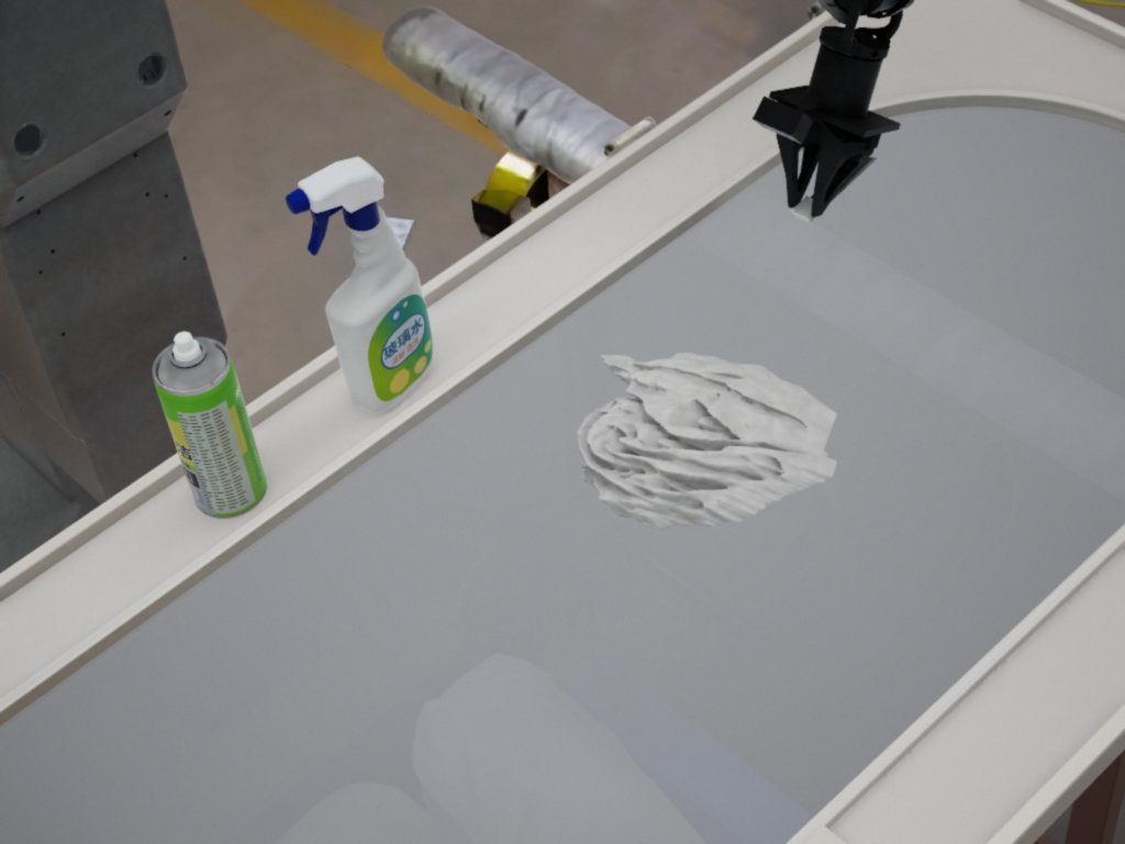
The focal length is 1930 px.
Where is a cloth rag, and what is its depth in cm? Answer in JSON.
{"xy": [726, 456], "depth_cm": 162.3}
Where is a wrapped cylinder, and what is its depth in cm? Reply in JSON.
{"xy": [444, 63], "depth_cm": 211.2}
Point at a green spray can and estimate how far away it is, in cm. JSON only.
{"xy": [201, 420], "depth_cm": 156.7}
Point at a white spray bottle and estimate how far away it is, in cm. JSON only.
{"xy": [372, 339], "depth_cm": 165.9}
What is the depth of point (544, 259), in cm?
185.1
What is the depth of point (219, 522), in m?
1.66
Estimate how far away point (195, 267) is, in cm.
182.2
